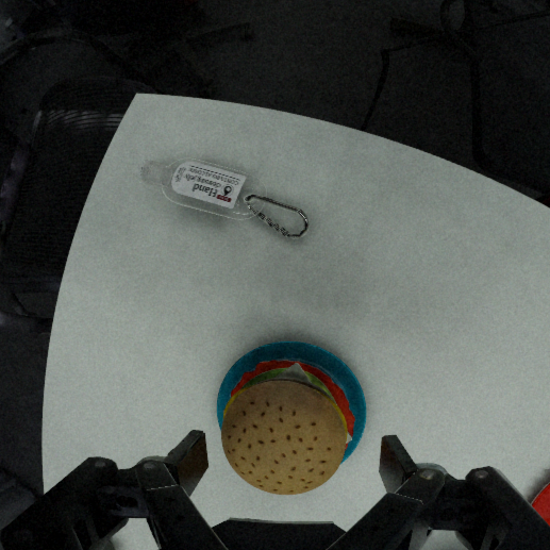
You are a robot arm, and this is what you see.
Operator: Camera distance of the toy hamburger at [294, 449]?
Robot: It's roughly 13.5 cm from the lens.
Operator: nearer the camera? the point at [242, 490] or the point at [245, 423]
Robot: It looks like the point at [245, 423] is nearer.
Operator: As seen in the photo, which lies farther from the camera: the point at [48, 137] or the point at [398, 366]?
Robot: I'd go with the point at [48, 137].
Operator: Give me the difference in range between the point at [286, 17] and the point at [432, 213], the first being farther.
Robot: Roughly 89.8 cm.
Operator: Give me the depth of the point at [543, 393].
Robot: I'd say 17.8 cm.
